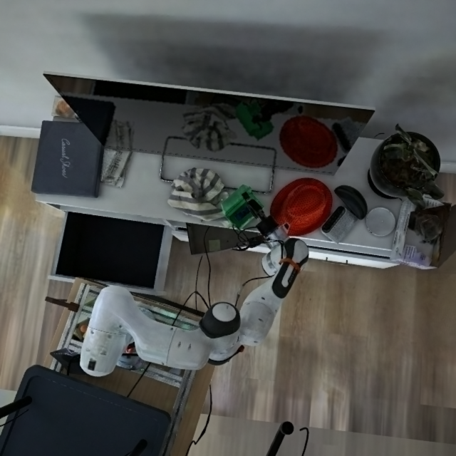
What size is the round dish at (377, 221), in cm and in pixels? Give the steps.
Real span ≈ 11.7 cm
Edge pixels: (365, 221), (395, 221)
Span in the image = 395 - 365 = 30 px
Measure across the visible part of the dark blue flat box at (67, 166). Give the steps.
Real span ≈ 31.4 cm
Edge pixels: (64, 195), (74, 121)
Span in the image = sqrt((74 - 64)^2 + (195 - 121)^2) = 75 px
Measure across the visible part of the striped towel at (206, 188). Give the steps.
Real span ≈ 20.4 cm
Edge pixels: (197, 217), (212, 170)
Span in the image = sqrt((212 - 197)^2 + (217 - 170)^2) = 49 px
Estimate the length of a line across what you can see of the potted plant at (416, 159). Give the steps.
Real span ≈ 23.2 cm
Edge pixels: (395, 197), (428, 138)
Span in the image = sqrt((428 - 395)^2 + (197 - 138)^2) = 68 px
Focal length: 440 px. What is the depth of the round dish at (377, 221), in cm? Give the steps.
Distance from the camera = focal length * real span / span in the image = 440 * 11.7 / 30 = 171.6 cm
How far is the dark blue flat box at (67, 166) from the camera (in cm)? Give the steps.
Distance from the camera = focal length * real span / span in the image = 440 * 31.4 / 75 = 184.2 cm
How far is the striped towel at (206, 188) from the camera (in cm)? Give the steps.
Distance from the camera = focal length * real span / span in the image = 440 * 20.4 / 49 = 183.2 cm
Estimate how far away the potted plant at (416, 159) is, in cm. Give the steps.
Distance from the camera = focal length * real span / span in the image = 440 * 23.2 / 68 = 150.1 cm
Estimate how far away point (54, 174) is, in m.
1.836
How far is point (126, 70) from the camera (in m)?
1.671
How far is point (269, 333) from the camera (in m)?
2.321
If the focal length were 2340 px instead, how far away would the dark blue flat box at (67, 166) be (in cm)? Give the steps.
Distance from the camera = focal length * real span / span in the image = 2340 * 31.4 / 75 = 979.7 cm
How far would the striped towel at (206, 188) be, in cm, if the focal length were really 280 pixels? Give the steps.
Distance from the camera = focal length * real span / span in the image = 280 * 20.4 / 49 = 116.6 cm
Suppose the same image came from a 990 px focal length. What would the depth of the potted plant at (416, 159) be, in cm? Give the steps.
Distance from the camera = focal length * real span / span in the image = 990 * 23.2 / 68 = 337.8 cm
